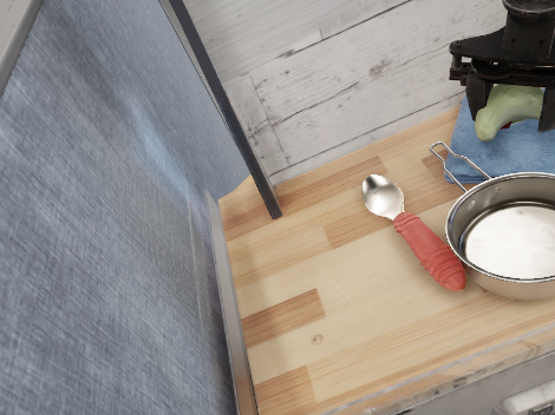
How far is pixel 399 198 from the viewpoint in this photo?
42.2 centimetres

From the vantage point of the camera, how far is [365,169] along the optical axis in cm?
46.8

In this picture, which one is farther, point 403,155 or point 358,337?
point 403,155

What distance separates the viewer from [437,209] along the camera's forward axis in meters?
0.403

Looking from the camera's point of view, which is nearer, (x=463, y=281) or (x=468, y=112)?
(x=463, y=281)

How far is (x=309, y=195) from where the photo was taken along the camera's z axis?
471 mm

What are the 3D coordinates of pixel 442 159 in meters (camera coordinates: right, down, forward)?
(0.133, -0.038, 0.400)

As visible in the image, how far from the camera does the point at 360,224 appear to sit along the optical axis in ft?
1.384

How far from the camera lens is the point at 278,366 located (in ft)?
1.167

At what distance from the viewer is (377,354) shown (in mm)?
334

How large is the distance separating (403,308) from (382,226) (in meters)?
0.082

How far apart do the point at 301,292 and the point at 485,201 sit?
6.24 inches

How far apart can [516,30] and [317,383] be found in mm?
264

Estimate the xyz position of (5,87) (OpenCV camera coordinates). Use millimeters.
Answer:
(-148, -65, 276)

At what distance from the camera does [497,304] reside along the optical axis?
1.075ft

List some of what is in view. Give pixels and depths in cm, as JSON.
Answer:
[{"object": "spoon", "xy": [384, 195], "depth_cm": 43.1}, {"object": "silver pot", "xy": [491, 243], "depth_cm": 36.0}]

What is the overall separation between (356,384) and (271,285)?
0.117 meters

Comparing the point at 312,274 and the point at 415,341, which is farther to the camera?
the point at 312,274
